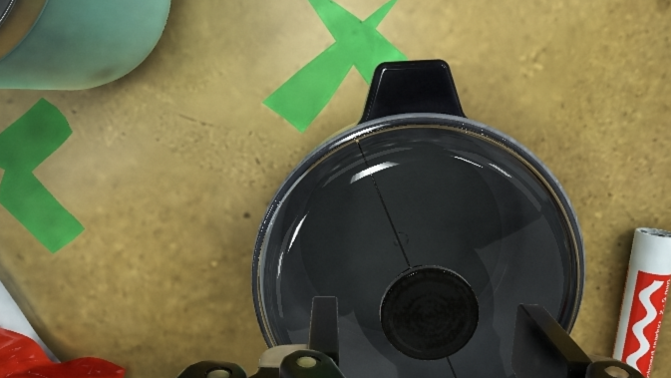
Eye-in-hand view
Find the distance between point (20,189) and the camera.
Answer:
10.1in
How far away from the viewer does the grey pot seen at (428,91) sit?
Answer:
7.4in
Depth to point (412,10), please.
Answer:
9.4in
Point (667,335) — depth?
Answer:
10.5in
